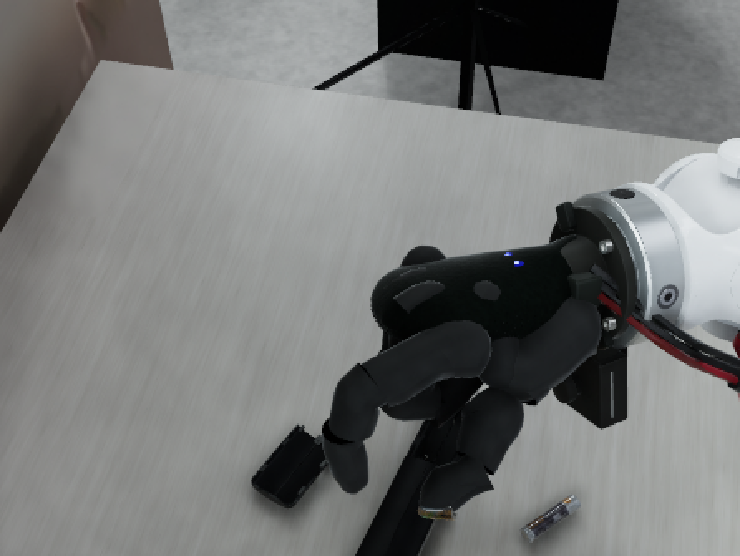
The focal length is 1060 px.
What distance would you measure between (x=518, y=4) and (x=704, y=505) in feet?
4.77

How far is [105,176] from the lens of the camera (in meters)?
0.88

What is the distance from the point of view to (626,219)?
19.78 inches

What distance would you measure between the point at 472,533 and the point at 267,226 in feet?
1.00

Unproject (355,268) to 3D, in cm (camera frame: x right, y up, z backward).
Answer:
(-1.1, 0.8, -81.5)

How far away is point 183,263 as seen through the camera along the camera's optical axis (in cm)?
82.2

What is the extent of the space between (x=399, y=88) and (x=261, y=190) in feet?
4.06

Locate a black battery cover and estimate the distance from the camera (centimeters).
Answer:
(296, 467), 70.5 centimeters

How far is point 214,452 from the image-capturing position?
0.71 meters

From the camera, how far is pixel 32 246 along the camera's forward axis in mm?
837

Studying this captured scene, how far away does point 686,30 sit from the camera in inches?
84.90

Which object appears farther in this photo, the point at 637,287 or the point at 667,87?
the point at 667,87

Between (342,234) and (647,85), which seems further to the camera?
(647,85)

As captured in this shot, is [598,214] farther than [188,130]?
No

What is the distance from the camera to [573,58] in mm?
2042

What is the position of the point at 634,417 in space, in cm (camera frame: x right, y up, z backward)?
(18.4, -9.7, -72.3)

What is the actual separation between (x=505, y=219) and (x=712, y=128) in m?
1.27

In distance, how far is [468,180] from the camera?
872 mm
